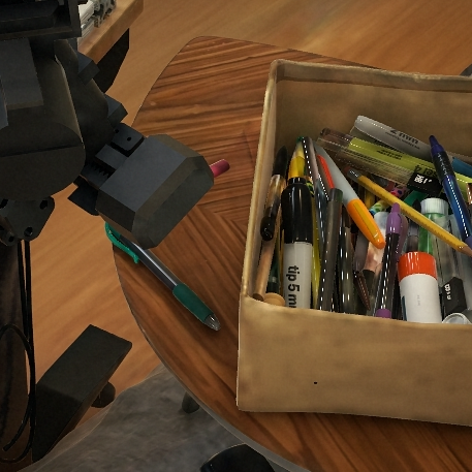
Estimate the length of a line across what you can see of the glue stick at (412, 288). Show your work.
Real span ~ 2.5 cm
Edge pixels: (399, 290), (437, 286)
Apparent span = sqrt((437 - 399)**2 + (290 - 286)**2) = 38 px
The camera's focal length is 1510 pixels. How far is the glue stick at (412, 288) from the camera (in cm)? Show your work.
Distance = focal length * real span / apparent span = 1510 * 2.5 / 38 = 99.3 cm
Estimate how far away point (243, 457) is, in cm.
145.0
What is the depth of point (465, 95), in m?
1.063
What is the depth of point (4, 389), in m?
1.703
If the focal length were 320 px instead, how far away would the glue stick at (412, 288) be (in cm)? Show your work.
Distance = focal length * real span / apparent span = 320 * 2.5 / 38 = 21.1 cm
